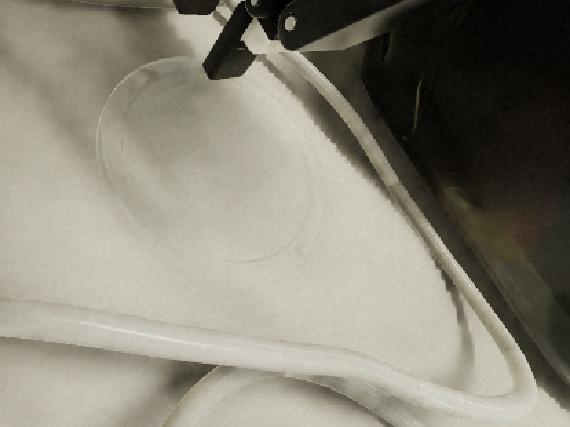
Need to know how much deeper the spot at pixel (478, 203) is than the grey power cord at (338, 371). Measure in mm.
About 112mm
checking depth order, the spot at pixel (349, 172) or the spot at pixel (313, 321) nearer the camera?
The spot at pixel (313, 321)
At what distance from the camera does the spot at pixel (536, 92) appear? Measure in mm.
About 169mm
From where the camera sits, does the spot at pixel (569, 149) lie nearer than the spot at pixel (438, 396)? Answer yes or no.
No
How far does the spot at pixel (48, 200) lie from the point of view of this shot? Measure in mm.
About 97mm
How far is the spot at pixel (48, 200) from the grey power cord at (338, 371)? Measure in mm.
About 106mm
